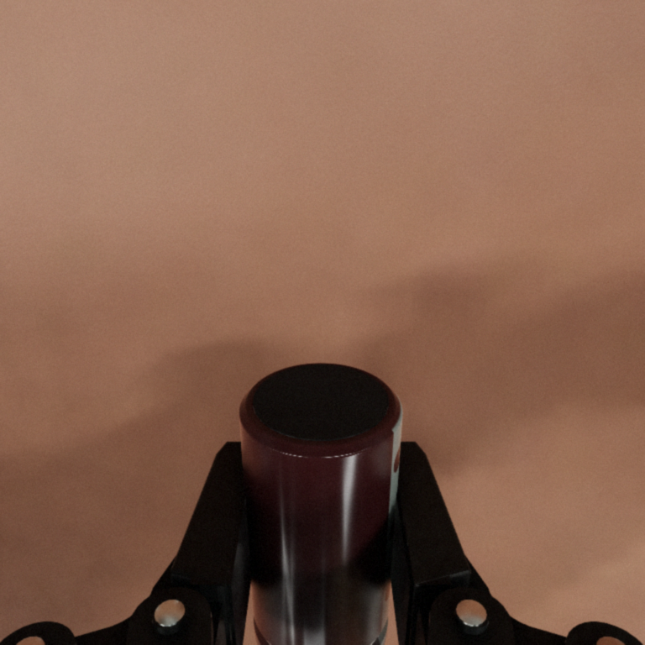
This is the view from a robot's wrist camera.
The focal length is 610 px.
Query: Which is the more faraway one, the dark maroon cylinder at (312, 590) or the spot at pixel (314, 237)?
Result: The spot at pixel (314, 237), I'd say.
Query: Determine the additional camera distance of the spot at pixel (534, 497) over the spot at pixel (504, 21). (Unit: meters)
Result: The gap is 0.054 meters.
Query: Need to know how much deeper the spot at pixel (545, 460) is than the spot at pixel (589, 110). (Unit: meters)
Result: Looks like 0.041 meters.
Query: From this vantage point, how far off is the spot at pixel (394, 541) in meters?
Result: 0.119 meters.
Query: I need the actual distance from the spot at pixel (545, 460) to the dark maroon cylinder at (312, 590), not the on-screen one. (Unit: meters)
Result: 0.095 meters or so.
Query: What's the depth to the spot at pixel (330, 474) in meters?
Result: 0.101 meters or so.
